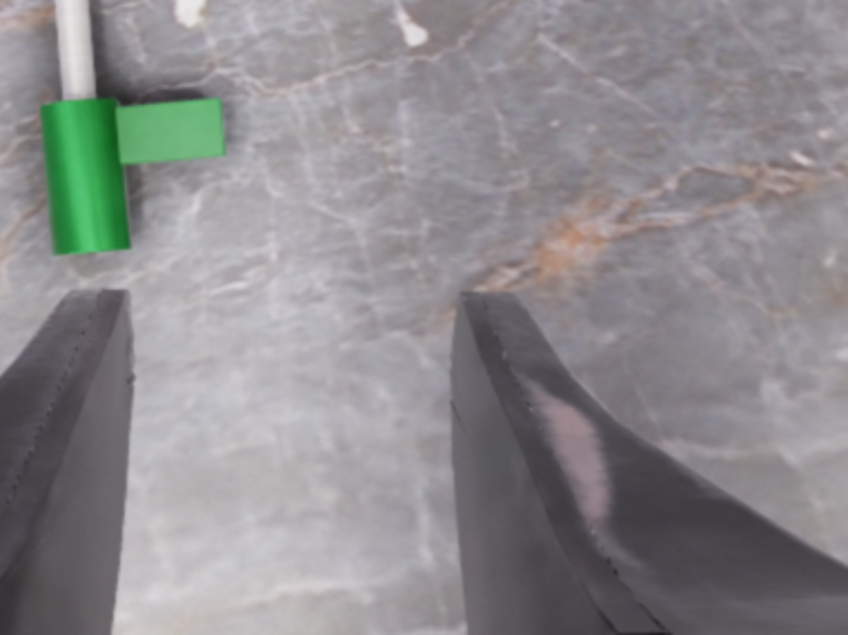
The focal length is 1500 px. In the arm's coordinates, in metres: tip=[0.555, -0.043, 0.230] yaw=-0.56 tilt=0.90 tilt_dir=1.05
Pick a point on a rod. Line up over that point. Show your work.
Rod: pixel (94, 157)
Where the gripper would land: (340, 234)
Gap right in the image ≈ -0.051 m
Gap up in the image ≈ 0.017 m
Image right, in the arm's axes = (cos(yaw), sin(yaw)) = (cos(-0.56), sin(-0.56)) = (0.847, -0.531)
Image up, in the arm's axes = (-sin(yaw), cos(yaw)) = (0.531, 0.847)
Move = gap right · image right + gap up · image up = -0.051 · (0.847, -0.531) + 0.017 · (0.531, 0.847) = (-0.034, 0.041) m
New position = tip + move = (0.555, -0.043) + (-0.034, 0.041) = (0.521, -0.002) m
Length of the move = √((-0.034)² + 0.041²) = 0.053 m
Already lined up (within 0.02 m)? 0.053 ≥ 0.02, so no
